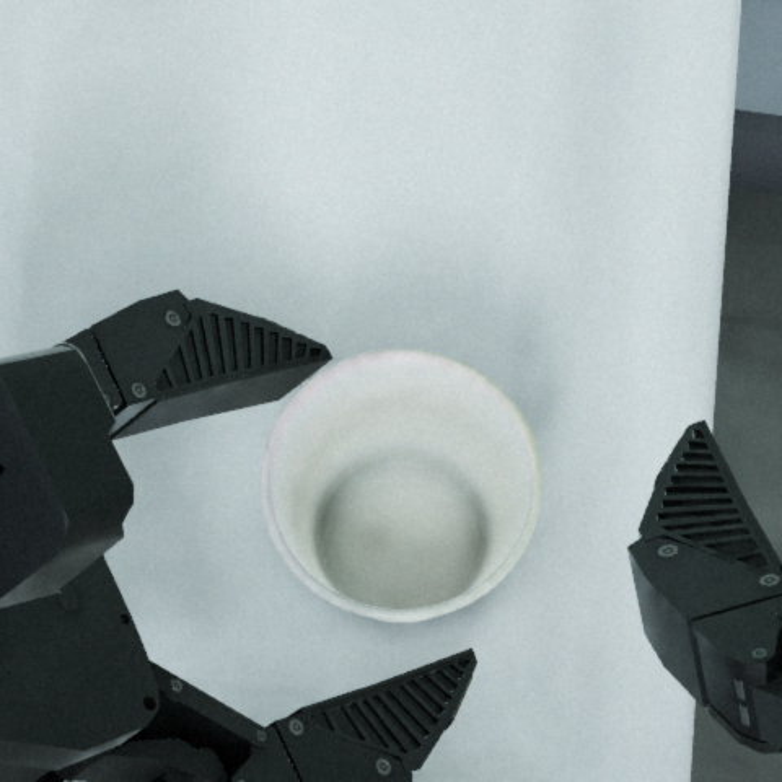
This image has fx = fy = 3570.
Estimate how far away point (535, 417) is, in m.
1.036
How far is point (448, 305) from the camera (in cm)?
104.8
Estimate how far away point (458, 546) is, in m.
1.026
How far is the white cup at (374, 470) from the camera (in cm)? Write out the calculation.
Actual size ≈ 7.5 cm
Edge pixels: (275, 421), (526, 546)
Size in the image = √((526 - 275)² + (546 - 421)²) = 280 px
Distance from the camera = focal length × actual size / size in the image = 3570 × 7.5 / 280 = 95.6 cm
